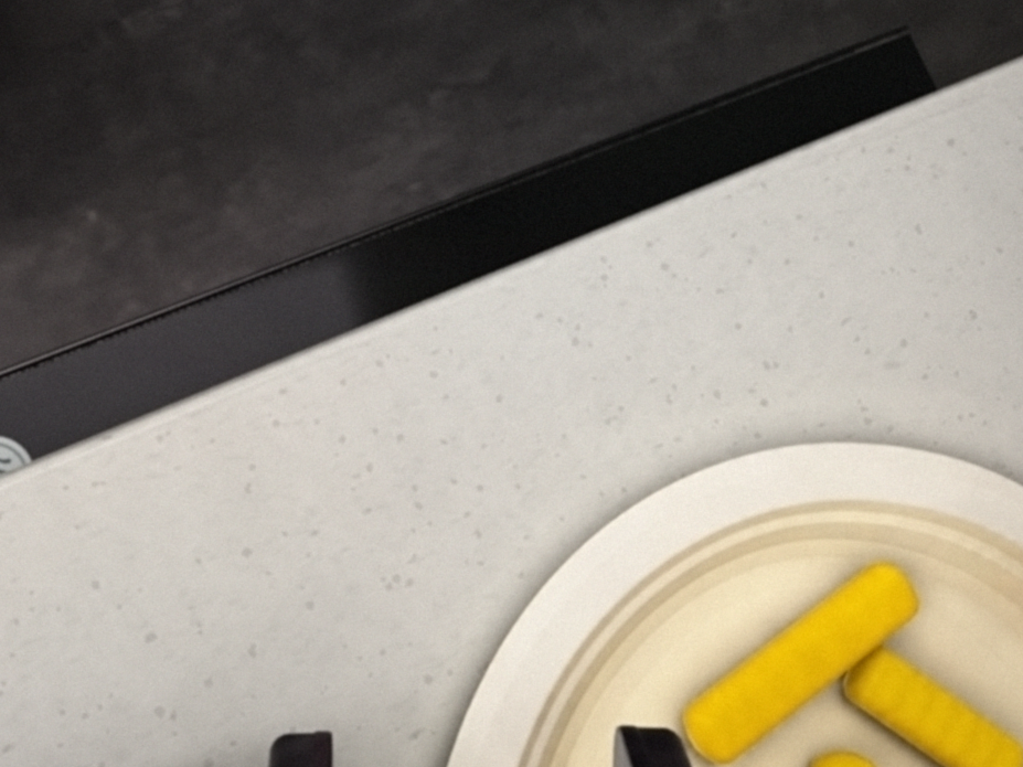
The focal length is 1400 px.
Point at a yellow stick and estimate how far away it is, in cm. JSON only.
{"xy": [873, 613], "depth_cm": 27.7}
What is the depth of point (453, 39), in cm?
124.9
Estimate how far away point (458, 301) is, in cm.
28.5
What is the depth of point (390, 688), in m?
0.267
